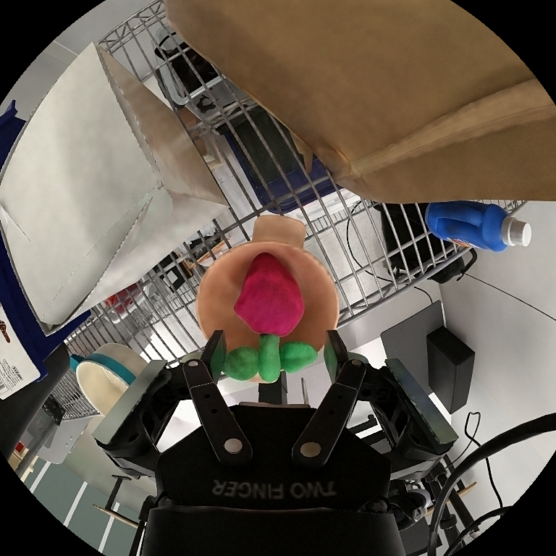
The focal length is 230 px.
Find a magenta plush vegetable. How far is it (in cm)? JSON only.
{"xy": [272, 291], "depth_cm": 18.2}
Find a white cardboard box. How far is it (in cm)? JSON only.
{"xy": [93, 219], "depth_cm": 7.4}
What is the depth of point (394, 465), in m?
0.054
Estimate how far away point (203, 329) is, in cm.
18.2
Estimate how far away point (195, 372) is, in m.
0.099
